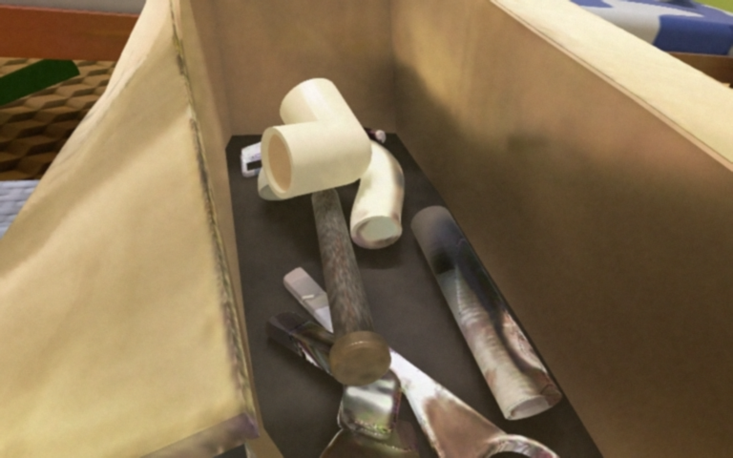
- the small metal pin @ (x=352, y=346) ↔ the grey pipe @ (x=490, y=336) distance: 6.8 centimeters.
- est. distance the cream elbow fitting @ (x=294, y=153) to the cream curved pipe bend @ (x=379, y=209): 5.4 centimeters.
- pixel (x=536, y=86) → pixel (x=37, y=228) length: 16.4 centimeters.
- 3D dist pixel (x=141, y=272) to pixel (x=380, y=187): 18.9 centimeters.
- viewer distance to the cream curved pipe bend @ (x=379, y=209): 23.9 centimeters.
